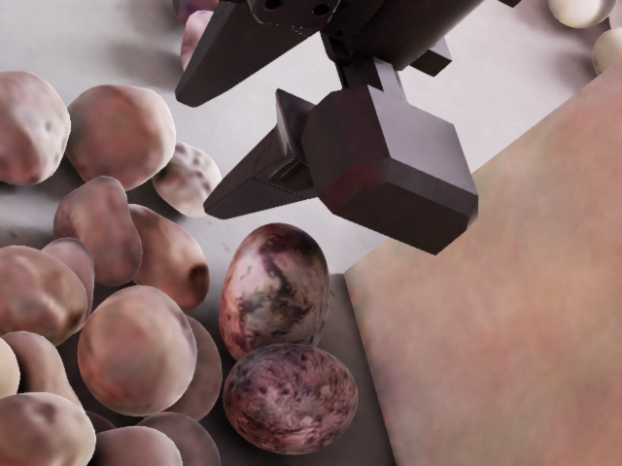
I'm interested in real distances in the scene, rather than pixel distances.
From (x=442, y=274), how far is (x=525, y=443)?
88 mm

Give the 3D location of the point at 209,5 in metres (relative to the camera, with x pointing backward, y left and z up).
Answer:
(-0.956, 0.042, 0.095)

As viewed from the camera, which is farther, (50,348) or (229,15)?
(229,15)

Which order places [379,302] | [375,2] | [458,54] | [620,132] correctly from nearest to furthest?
[375,2] < [620,132] < [379,302] < [458,54]

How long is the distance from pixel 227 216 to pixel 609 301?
14.7cm

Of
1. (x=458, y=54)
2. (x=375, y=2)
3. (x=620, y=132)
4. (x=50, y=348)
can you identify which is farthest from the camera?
(x=458, y=54)

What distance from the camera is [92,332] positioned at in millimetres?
743

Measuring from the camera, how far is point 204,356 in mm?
788

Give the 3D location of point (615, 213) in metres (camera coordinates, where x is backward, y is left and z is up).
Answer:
(-0.841, -0.111, 0.007)

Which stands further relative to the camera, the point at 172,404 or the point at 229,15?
the point at 229,15

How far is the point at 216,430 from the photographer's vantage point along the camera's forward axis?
82.4 cm

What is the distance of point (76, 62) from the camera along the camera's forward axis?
0.906 meters

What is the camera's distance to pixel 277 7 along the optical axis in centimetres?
76.5

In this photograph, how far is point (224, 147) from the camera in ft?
3.073

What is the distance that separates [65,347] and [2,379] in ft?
0.319

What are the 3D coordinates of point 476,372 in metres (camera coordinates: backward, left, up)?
(-0.864, -0.062, -0.052)

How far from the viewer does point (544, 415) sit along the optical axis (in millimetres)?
834

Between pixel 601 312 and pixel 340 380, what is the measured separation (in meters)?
0.098

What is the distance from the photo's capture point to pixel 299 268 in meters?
0.829

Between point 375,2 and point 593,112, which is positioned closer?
point 375,2

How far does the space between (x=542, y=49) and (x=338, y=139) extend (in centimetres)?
41.5

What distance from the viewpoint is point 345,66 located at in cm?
81.9

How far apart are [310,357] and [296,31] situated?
14.2cm
